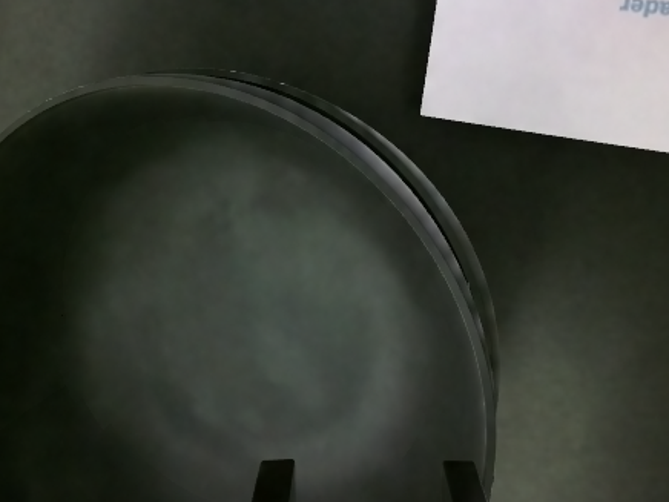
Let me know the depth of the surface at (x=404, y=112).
Around 28.0 cm.
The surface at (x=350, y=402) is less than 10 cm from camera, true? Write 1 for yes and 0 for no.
0
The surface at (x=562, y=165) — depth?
Close to 26.8 cm.
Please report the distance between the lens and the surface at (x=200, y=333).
Close to 28.8 cm.
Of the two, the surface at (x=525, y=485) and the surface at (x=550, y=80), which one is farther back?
The surface at (x=525, y=485) is further.
